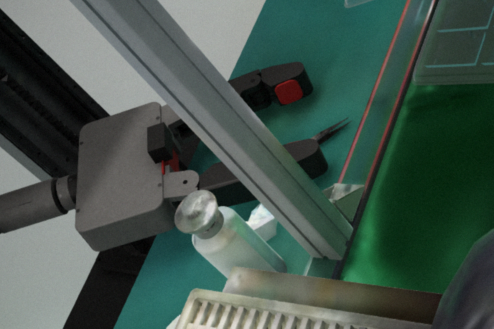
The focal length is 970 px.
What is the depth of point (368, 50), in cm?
119.7
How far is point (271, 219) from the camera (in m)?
1.07
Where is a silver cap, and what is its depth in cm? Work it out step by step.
Position in the image: (201, 218)
Endpoints: (183, 199), (217, 233)
Span in the image = sqrt((217 - 183)^2 + (233 - 199)^2) = 48 px
True span: about 4.9 cm
Distance = focal length * true span / span in the image = 970 * 4.9 / 48 = 99.0 cm
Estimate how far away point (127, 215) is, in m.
1.11
